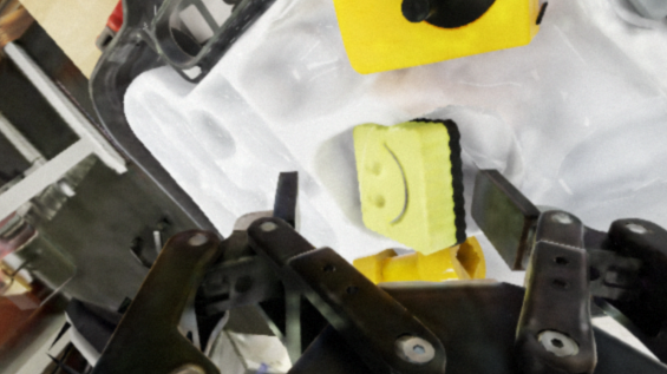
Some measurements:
**Move the jaws to point at the spot at [99, 73]: how far each way? Use a full sentence.**
The in-plane displacement between the gripper axis and the spot at [99, 73] amounts to 14.0 cm left and 3.0 cm up.

**You're looking through the wrist camera. How would you move to aim straight at the spot at [123, 48]? Use a full sentence.**
Depth aside, aligning with the spot at [123, 48] needs a move of 12.2 cm left and 4.4 cm up.

**How far does the TCP still need to travel forward to reach the level of the spot at [123, 48]? Use a full sentence.**
Depth-wise, along the approach, the spot at [123, 48] lies in front of the fingers by 7.2 cm.

